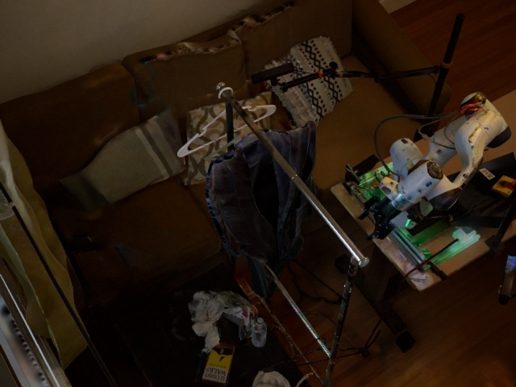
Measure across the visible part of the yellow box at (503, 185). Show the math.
True size ≈ 9.6 cm
Edge pixels: (499, 197), (507, 176)
Apparent size = sqrt((507 - 499)^2 + (197 - 176)^2) = 22 px
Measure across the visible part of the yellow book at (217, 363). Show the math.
True size ≈ 10.6 cm
Edge pixels: (205, 361), (230, 366)
Apparent size = sqrt((230 - 205)^2 + (366 - 361)^2) = 25 px
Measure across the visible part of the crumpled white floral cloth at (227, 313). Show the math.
True size ≈ 28.6 cm
Edge pixels: (192, 325), (253, 305)
Apparent size = sqrt((253 - 192)^2 + (325 - 305)^2) = 64 px
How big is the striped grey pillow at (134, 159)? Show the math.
True size ≈ 58.4 cm
Edge pixels: (70, 193), (180, 137)
Apparent size = sqrt((180 - 70)^2 + (193 - 137)^2) = 123 px
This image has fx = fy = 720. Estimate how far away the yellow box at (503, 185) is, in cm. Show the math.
Distance from the camera = focal length * true size / apparent size = 720 * 9.6 / 22 = 314.2 cm
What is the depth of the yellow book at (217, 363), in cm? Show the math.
Distance from the camera = focal length * true size / apparent size = 720 * 10.6 / 25 = 305.3 cm
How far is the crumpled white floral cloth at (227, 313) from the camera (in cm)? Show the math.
Distance from the camera = focal length * true size / apparent size = 720 * 28.6 / 64 = 321.8 cm
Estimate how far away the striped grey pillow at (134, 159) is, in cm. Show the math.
Distance from the camera = focal length * true size / apparent size = 720 * 58.4 / 123 = 341.9 cm
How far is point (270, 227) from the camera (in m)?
2.738
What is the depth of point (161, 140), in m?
3.473
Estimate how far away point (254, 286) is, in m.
3.183
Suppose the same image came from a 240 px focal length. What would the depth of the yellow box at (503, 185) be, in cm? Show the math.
Distance from the camera = focal length * true size / apparent size = 240 * 9.6 / 22 = 104.7 cm
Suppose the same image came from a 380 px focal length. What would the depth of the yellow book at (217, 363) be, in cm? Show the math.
Distance from the camera = focal length * true size / apparent size = 380 * 10.6 / 25 = 161.1 cm
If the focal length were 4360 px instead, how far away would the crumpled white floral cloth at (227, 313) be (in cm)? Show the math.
Distance from the camera = focal length * true size / apparent size = 4360 * 28.6 / 64 = 1948.4 cm
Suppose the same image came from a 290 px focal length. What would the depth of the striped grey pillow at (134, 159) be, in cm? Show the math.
Distance from the camera = focal length * true size / apparent size = 290 * 58.4 / 123 = 137.7 cm
